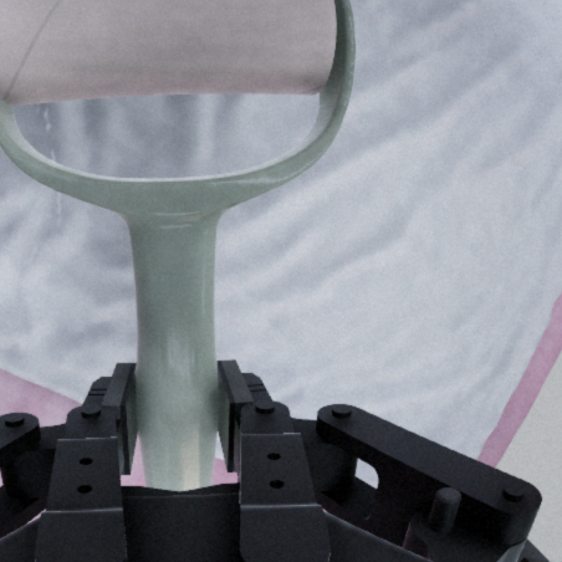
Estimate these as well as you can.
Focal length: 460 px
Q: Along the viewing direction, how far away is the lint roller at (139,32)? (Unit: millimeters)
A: Estimated at 104 mm.
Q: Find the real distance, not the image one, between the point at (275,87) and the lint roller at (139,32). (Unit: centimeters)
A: roughly 4.5 cm
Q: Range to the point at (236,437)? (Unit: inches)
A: Around 4.5 in.
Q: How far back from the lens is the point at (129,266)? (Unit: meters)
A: About 0.201 m from the camera.
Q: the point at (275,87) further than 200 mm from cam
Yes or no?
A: no
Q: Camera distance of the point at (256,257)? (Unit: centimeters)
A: Maybe 21.7 cm.
